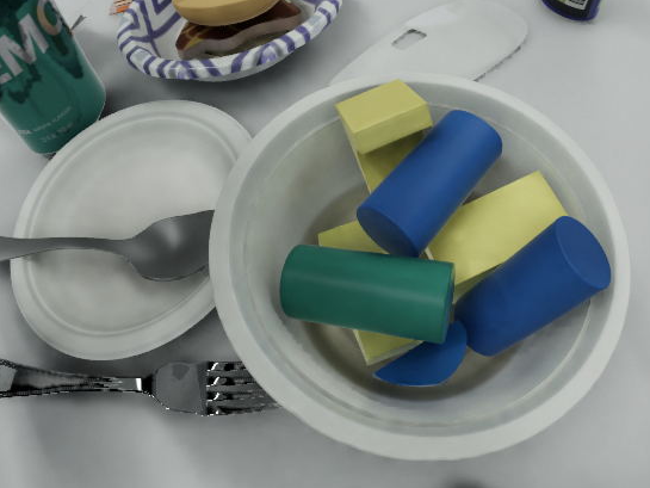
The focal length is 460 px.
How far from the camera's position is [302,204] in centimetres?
20.2

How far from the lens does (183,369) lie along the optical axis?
0.635ft

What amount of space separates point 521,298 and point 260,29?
228 millimetres

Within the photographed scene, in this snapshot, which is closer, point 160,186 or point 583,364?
point 583,364

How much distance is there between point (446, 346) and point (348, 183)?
3.62 inches

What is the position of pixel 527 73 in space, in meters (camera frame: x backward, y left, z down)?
(-0.265, -0.129, -0.113)

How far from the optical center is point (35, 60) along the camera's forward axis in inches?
7.96

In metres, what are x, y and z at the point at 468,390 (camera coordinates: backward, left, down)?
(-0.174, -0.058, 0.060)

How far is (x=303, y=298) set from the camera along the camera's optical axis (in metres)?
0.163

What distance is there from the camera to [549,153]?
6.81 inches

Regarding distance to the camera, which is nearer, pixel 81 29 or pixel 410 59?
pixel 410 59

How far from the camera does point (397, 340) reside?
17.8 cm

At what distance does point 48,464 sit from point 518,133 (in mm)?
270

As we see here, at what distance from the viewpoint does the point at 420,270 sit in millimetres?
153

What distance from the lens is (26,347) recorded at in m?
0.210

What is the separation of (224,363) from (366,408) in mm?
79

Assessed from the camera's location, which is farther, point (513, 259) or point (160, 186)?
point (160, 186)

